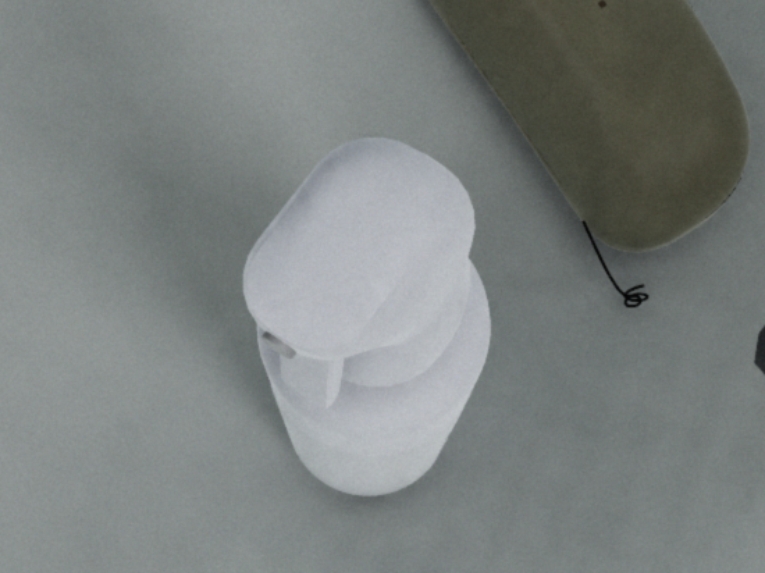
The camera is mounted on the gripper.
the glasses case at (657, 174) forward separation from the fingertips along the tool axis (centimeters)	29.0
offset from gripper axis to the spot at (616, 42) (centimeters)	right by 9.4 / down by 1.7
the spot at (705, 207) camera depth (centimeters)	42.1
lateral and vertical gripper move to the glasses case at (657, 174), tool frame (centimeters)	right by 10.8 / down by 6.3
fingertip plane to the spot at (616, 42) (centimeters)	30.7
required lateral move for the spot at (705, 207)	right
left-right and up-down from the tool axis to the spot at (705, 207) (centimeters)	right by 13.0 / down by 7.8
